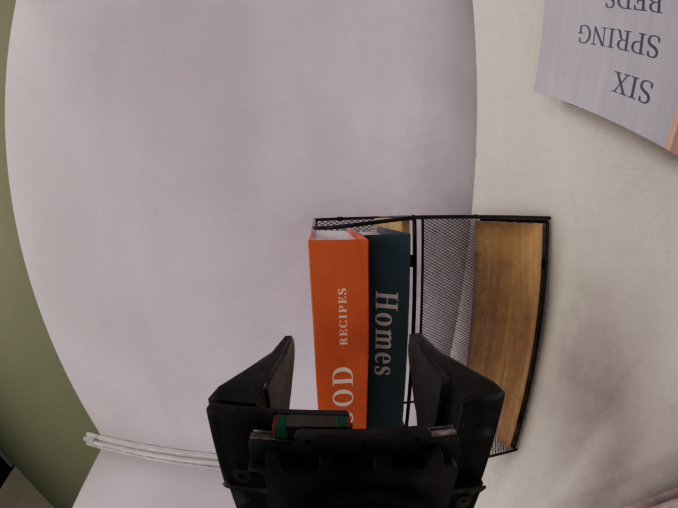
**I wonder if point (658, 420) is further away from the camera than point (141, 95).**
no

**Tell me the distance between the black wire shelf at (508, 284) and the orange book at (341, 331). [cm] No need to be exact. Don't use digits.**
twenty-four centimetres

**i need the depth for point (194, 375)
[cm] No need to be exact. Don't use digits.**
sixty-one centimetres

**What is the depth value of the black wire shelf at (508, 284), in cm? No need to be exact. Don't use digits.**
thirty-six centimetres

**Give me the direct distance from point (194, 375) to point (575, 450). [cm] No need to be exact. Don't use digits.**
sixty-eight centimetres

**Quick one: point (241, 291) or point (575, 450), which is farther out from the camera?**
point (241, 291)

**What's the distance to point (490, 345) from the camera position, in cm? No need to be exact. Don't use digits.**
forty centimetres

